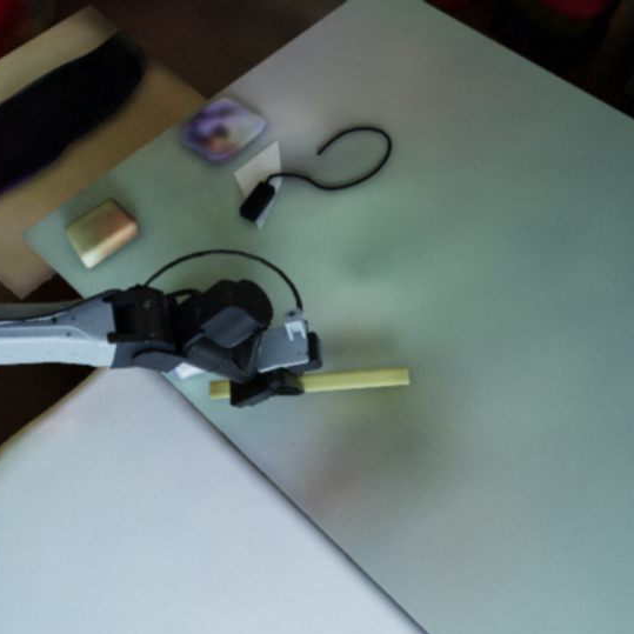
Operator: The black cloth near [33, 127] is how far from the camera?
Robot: Approximately 135.0 centimetres.
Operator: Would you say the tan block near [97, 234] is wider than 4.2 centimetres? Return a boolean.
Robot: True
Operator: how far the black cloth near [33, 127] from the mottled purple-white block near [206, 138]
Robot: Around 45.2 centimetres.
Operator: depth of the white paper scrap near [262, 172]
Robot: The camera is 113.6 centimetres from the white paper scrap near [262, 172].
